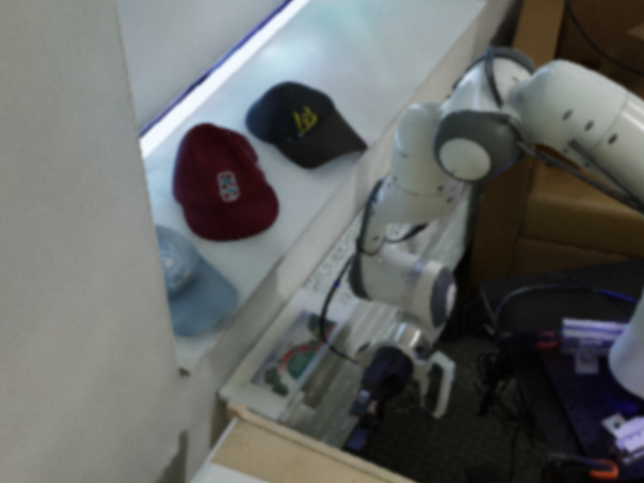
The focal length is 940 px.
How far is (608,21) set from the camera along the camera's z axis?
8.332ft

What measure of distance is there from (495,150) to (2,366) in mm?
670

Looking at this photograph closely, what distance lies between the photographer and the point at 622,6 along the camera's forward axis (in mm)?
2503

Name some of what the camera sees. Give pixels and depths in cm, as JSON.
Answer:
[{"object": "open wooden drawer", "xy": [300, 459], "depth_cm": 149.5}, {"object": "dark red cap", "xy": [228, 186], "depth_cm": 176.7}]

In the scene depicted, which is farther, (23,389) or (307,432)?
(307,432)

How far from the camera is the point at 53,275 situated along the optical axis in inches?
44.27

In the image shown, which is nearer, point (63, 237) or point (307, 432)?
point (63, 237)

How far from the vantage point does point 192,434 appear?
1673 mm

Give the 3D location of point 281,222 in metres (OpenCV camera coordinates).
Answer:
(-0.078, -0.035, 1.775)

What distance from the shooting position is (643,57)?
225.2 centimetres

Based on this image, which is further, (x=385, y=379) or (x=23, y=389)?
(x=385, y=379)

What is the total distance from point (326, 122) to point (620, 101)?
2.615 feet

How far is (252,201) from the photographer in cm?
179.4

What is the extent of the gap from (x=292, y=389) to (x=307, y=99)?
59.6 centimetres

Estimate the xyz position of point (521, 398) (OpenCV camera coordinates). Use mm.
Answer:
(345, 273, 1638)

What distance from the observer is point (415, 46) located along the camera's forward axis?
2.20 metres

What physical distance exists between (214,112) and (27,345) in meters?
0.99

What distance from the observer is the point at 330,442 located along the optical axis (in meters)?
2.03
